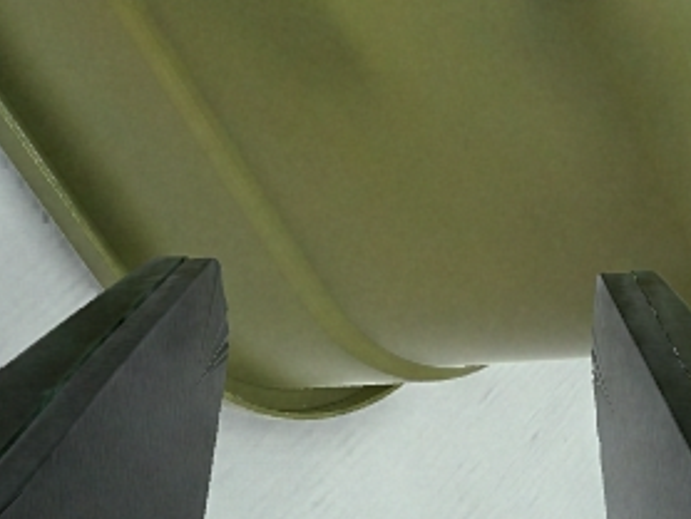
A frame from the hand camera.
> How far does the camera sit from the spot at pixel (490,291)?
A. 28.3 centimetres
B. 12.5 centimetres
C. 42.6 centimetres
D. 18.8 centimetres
A
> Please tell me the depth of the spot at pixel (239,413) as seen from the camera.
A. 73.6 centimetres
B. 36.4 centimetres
B
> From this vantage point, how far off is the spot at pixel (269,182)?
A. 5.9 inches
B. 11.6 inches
B
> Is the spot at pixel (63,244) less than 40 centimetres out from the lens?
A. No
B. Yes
B
